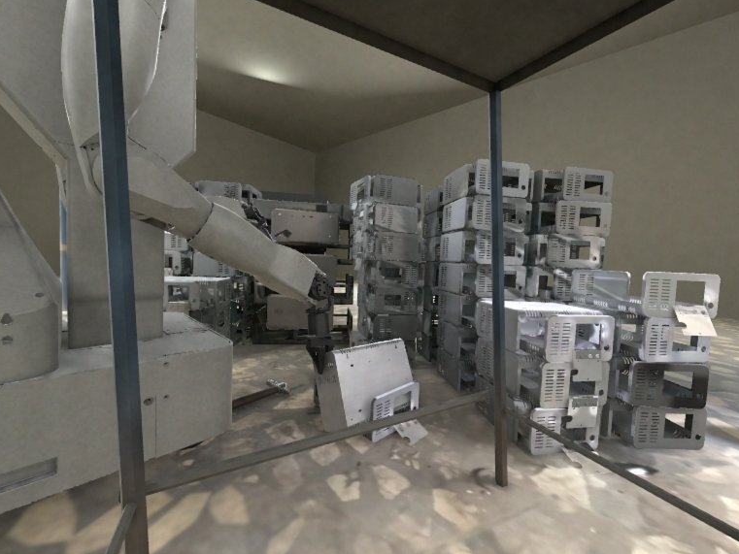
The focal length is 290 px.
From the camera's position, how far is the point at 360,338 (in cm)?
125.3

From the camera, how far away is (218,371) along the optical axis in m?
0.62

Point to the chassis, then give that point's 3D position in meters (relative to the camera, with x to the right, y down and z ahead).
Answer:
[509,191], at (0.458, -0.280, 0.964)

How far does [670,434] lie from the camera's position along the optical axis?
814 mm

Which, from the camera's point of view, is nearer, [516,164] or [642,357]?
[642,357]

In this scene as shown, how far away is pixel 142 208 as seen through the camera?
48.2 cm

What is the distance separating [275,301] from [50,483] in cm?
96.3

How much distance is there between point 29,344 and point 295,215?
1.03 metres

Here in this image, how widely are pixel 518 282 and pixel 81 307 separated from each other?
116.5cm

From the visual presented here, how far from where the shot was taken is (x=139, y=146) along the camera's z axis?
48.4 cm

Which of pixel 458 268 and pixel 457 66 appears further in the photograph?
pixel 458 268

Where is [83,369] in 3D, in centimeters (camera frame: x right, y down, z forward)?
(-46.8, 15.1, 48.2)

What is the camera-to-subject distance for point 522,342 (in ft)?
2.50

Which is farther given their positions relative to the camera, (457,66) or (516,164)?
(516,164)

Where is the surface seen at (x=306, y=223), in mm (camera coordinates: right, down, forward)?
(-297, -251, 1386)

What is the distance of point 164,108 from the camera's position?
2.130ft

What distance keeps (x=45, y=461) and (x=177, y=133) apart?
2.136 ft

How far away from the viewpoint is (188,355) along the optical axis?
1.893ft
